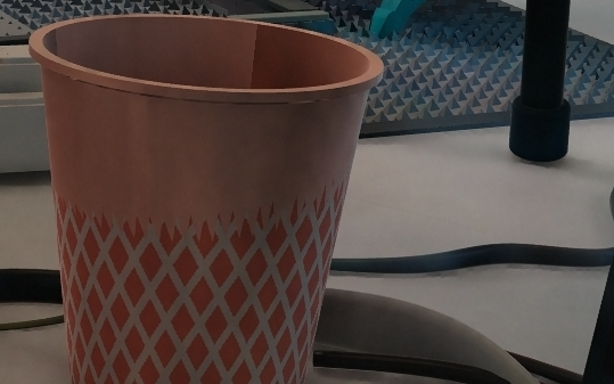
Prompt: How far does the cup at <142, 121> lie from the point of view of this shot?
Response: approx. 435mm

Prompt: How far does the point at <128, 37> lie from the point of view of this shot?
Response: approx. 491mm

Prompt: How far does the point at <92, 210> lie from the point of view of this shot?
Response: approx. 449mm

